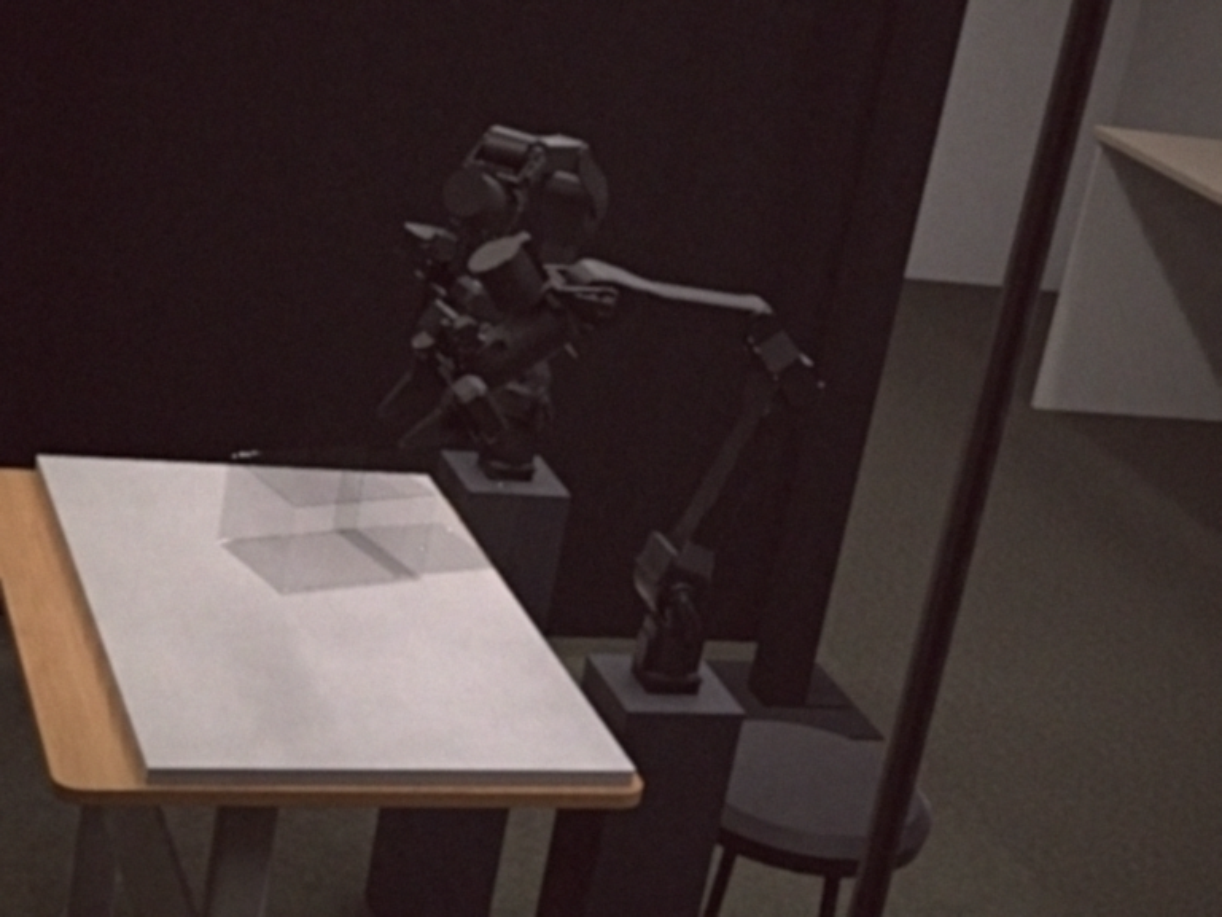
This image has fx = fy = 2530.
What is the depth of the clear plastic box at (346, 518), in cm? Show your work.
Physical size ≈ 35.6 cm
Endpoints: (218, 527), (520, 506)
Size in pixels = √((520 - 218)² + (527 - 506)²) = 303 px
Depth = focal length · physical size / size in pixels = 2530 · 35.6 / 303 = 297.3 cm
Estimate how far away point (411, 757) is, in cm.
254.4
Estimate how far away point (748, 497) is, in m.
4.523
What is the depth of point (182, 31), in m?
3.871
